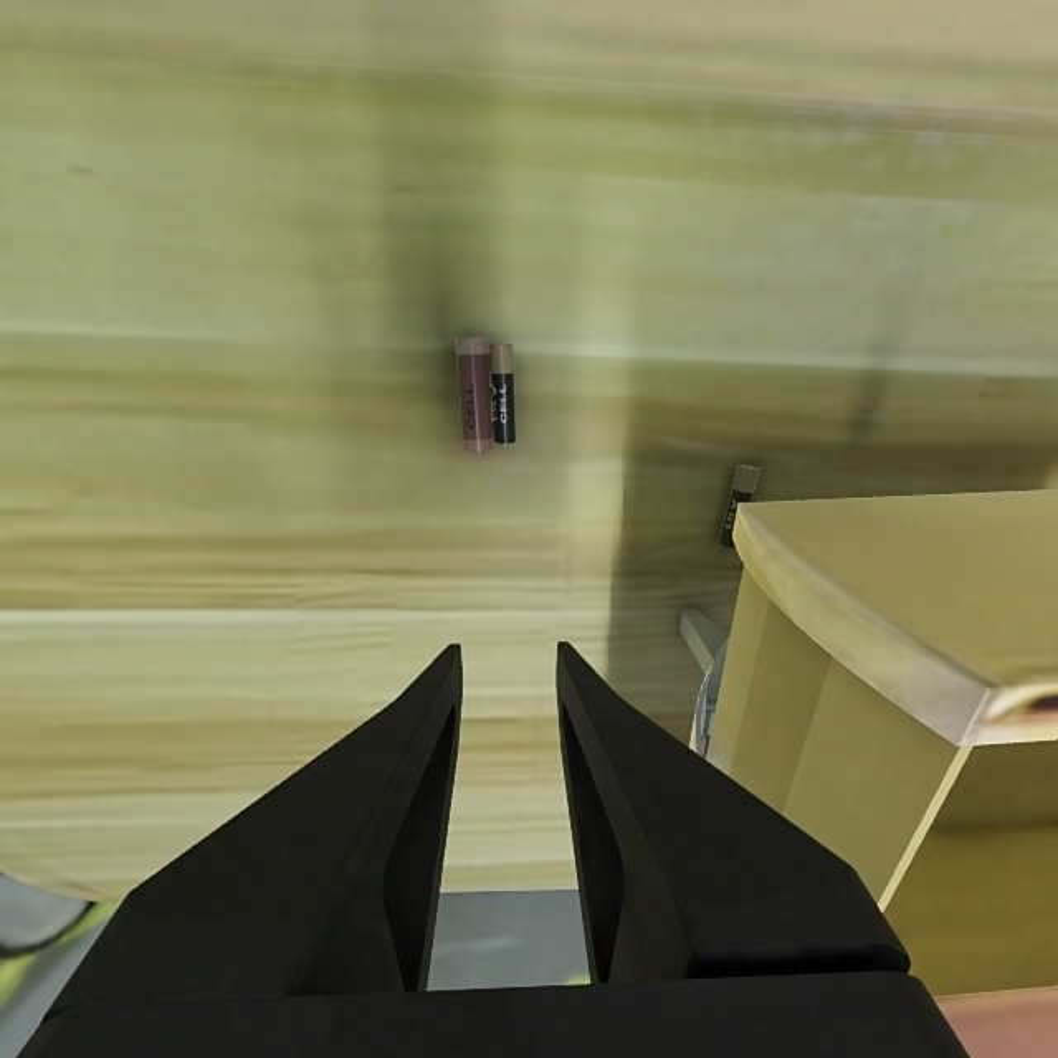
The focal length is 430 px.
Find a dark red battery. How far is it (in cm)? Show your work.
Pixel: (476, 422)
Edge pixels: (471, 337), (479, 452)
Span in pixels = √((479 − 471)² + (452 − 337)²) = 115 px
Physical span ≈ 4.9 cm
Distance = focal length × physical span ÷ span in pixels = 430 × 4.9 ÷ 115 = 18.3 cm
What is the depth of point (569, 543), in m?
0.24
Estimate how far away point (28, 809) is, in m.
0.29
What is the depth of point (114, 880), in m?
0.32
